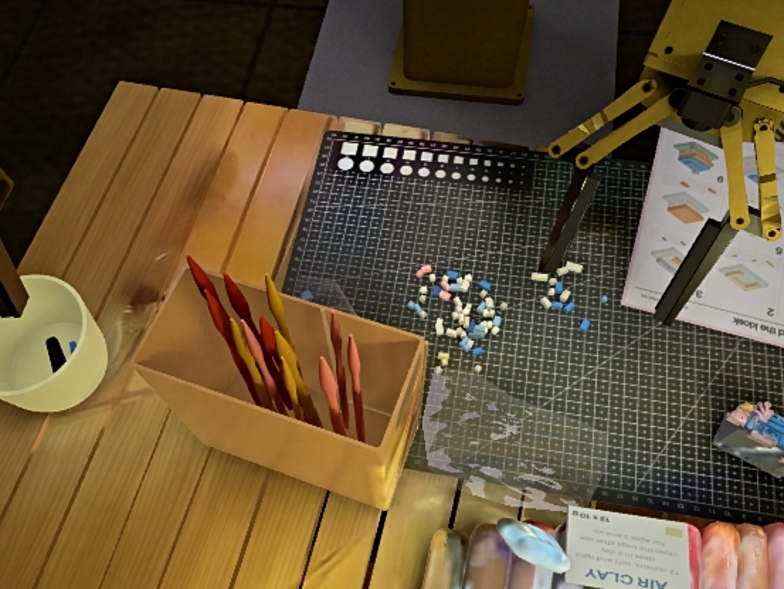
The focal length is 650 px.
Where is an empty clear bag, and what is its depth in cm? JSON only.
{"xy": [505, 452], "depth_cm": 44.5}
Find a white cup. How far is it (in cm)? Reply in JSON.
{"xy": [57, 307], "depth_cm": 50.5}
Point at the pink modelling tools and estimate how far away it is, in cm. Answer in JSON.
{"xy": [339, 426], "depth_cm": 37.5}
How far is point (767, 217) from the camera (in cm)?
37.2
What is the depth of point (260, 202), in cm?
56.9
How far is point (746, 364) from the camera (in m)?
0.476
